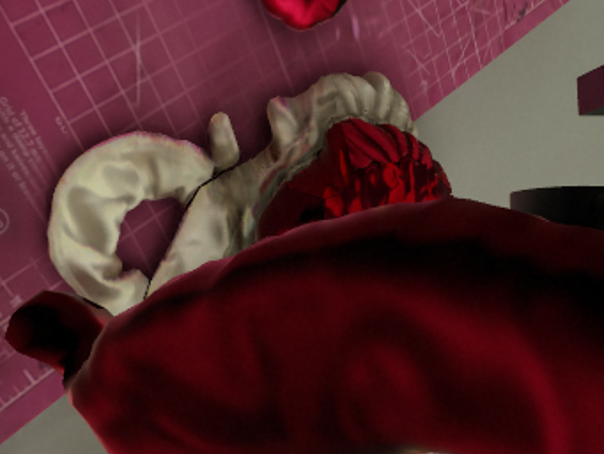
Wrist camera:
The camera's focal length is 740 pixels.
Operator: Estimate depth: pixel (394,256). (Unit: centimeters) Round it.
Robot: 7cm
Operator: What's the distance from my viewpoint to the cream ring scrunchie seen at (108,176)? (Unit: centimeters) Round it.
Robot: 29cm
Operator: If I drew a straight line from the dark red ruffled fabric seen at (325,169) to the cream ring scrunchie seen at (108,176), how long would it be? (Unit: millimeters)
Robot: 85mm
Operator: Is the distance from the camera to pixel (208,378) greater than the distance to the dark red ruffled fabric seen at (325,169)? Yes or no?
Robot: No
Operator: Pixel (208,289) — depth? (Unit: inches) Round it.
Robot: 3in
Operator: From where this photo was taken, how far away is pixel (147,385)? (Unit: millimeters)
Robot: 84mm
